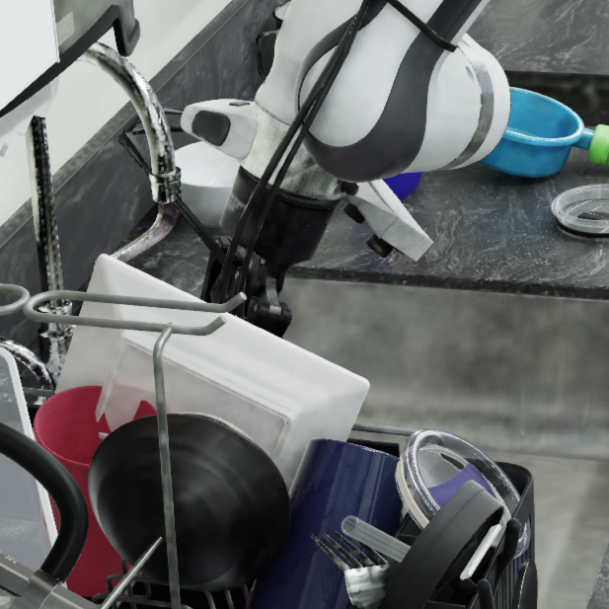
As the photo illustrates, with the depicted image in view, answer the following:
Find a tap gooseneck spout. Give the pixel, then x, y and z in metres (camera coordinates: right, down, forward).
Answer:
(161,169), at (-0.101, -0.096, 1.624)

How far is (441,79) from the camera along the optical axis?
1542 millimetres

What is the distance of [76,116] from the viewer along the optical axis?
6.502 ft

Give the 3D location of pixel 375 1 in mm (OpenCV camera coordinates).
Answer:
(47, -200, 1516)

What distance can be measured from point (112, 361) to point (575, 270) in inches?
26.34

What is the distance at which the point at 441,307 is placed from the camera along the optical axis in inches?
77.62

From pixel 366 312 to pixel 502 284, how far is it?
0.413ft

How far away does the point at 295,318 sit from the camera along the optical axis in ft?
6.611

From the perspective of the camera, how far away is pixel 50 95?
1530mm

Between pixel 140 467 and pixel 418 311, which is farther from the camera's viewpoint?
pixel 418 311

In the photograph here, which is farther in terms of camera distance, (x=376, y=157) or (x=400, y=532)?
(x=376, y=157)

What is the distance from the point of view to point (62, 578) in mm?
1252

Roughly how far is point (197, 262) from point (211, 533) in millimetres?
778

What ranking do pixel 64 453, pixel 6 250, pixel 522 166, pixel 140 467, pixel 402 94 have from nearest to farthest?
pixel 140 467 < pixel 64 453 < pixel 402 94 < pixel 6 250 < pixel 522 166

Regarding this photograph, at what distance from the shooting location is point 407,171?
5.164ft

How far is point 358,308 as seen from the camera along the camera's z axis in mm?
1995

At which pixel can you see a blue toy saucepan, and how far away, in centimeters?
(525,139), 209.0 centimeters

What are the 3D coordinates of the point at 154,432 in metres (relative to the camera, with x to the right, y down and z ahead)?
(-0.083, 0.071, 1.266)

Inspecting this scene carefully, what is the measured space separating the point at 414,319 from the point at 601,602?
0.536m
